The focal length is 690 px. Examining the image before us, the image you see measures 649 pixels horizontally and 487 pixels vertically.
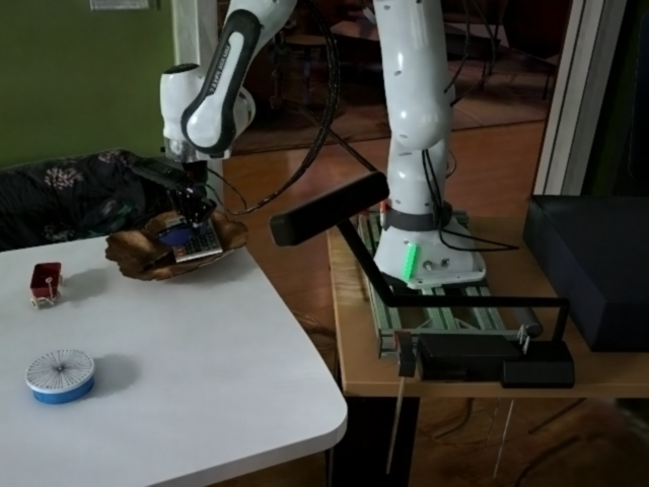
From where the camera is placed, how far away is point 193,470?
38.19 inches

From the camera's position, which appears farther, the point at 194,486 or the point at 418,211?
the point at 418,211

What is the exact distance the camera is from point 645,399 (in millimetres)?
2267

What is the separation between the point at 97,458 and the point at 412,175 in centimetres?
69.8

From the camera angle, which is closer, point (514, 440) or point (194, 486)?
point (194, 486)

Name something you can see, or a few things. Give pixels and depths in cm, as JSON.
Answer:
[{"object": "dark sunglasses", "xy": [166, 236], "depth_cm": 143.0}, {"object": "blue round container", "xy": [61, 398], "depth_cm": 106.9}, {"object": "red toy cart", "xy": [41, 288], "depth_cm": 128.2}]

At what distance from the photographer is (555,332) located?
3.752 feet

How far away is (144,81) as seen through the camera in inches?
79.15

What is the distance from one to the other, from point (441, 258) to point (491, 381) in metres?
0.272

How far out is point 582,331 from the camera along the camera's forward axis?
126.9 cm

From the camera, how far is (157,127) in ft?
6.833

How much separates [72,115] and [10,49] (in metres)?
0.233

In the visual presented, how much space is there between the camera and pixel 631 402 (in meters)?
2.250

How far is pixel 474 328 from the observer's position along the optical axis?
1.216m

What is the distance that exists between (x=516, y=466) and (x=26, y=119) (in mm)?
1709

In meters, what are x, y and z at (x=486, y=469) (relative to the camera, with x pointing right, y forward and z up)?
(0.463, 1.969, -0.646)

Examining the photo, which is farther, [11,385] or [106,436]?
[11,385]

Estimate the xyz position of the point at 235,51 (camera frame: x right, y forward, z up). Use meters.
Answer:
(-0.149, 1.151, 0.322)
